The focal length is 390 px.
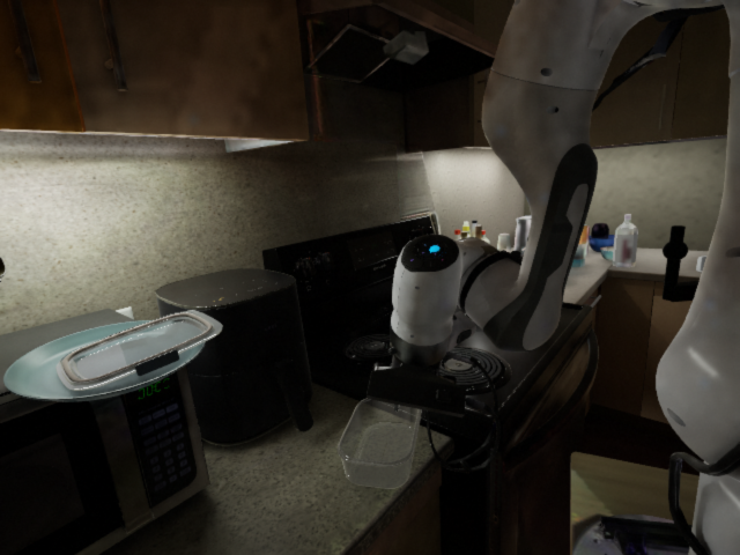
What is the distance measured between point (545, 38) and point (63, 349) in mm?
697

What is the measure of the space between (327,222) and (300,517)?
0.878 meters

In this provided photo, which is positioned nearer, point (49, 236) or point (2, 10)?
point (2, 10)

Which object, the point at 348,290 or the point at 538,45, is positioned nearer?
the point at 538,45

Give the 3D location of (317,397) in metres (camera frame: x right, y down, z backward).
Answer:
(-0.127, 0.289, -0.952)

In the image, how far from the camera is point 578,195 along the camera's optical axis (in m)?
0.404

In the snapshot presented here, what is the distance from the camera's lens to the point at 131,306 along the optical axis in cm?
86.3

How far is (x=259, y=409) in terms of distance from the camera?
789mm

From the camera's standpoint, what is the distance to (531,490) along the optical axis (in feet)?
2.936

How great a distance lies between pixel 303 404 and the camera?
784 millimetres

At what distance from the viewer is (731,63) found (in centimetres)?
25.8

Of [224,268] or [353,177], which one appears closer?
[224,268]

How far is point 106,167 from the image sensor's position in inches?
31.53

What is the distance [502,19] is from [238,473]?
1689 mm

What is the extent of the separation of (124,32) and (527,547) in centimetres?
126.4

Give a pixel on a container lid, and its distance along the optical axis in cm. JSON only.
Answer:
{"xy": [160, 343], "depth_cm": 55.5}

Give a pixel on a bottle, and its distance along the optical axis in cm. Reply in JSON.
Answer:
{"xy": [627, 230], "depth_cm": 188.6}

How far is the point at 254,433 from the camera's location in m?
0.788

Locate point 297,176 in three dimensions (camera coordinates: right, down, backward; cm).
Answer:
(-21.6, -30.2, -117.9)
